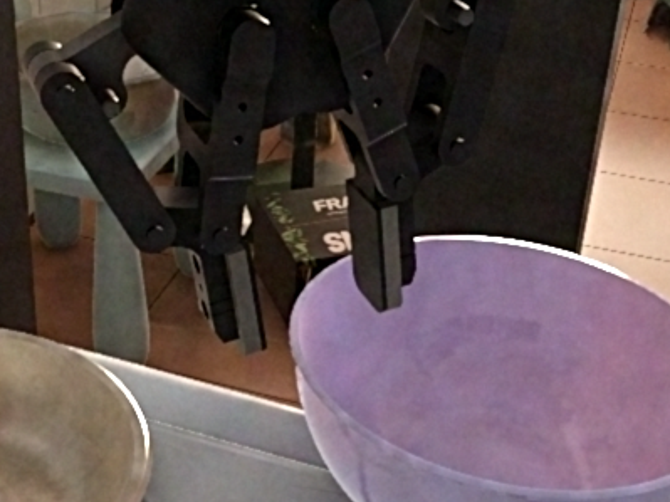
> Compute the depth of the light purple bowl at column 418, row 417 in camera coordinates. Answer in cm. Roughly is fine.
48 cm.
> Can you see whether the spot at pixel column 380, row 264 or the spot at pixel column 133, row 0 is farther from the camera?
The spot at pixel column 380, row 264.
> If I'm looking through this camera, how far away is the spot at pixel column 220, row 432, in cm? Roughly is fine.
47 cm.
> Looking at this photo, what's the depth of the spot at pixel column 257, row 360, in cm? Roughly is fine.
182 cm.
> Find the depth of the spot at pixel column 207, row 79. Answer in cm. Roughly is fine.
31 cm.
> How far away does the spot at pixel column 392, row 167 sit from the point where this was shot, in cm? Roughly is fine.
35 cm.
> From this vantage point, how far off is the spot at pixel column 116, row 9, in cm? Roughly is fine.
31 cm.
